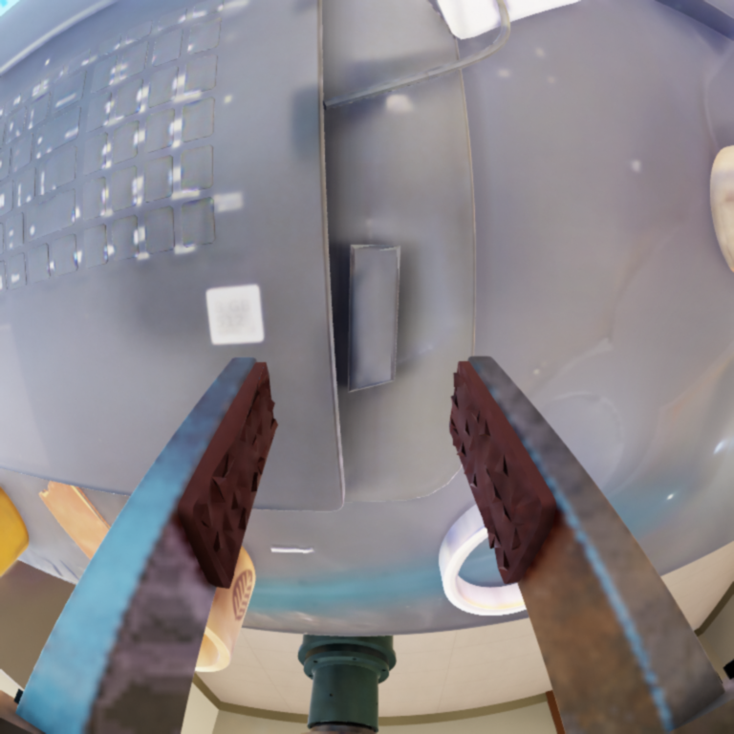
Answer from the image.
The lateral offset of the white tape roll from the gripper fingertips is 2.0 inches to the right.
The separation between the fingertips and the rectangular block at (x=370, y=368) measures 2.1 inches.
Pointing the fingers straight at the surface at (x=470, y=24) calls for a shift of 1.7 inches to the right and 4.6 inches up.
